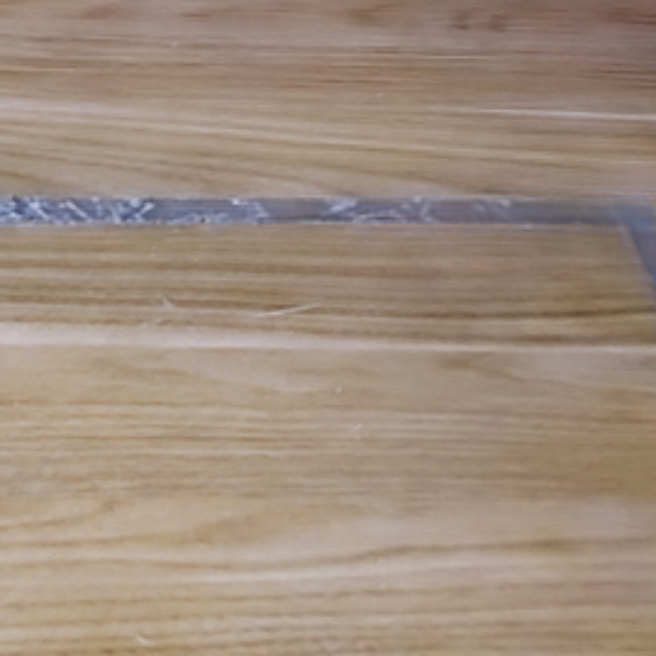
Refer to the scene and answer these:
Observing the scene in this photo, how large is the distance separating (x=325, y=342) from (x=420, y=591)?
0.13 m

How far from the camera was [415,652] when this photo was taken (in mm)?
364

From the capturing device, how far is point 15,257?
45.4cm

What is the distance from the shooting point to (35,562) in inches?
13.91

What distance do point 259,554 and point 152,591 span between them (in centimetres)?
4.6

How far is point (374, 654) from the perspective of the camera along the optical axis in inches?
14.16

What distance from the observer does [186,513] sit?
38.2cm

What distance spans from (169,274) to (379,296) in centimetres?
10.3

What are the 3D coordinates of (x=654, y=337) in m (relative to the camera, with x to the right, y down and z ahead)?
(0.153, 0.007, 0.499)

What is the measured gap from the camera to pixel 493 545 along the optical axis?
40.3 centimetres

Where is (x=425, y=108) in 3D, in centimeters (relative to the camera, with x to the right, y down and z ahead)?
(5.2, -12.3, 58.7)

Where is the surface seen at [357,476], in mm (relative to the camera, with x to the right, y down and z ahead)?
(11, 64, 411)

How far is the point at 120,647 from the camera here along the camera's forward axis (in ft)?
1.11

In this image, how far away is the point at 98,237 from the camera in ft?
1.55

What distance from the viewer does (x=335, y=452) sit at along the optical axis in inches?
16.42
